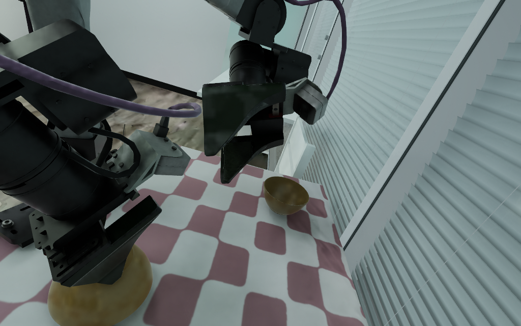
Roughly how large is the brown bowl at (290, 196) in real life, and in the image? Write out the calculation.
True size ≈ 11.7 cm
Opposite edges: (267, 178), (299, 210)
Size in pixels = √((299 - 267)² + (210 - 178)²) = 45 px
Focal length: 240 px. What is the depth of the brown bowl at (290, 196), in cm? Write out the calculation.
Depth = focal length · true size / size in pixels = 240 · 11.7 / 45 = 62.4 cm
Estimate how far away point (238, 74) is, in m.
0.35
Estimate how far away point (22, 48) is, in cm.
16.4
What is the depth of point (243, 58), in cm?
36.2
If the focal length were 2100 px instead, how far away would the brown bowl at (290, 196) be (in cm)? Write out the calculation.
Depth = focal length · true size / size in pixels = 2100 · 11.7 / 45 = 546.0 cm
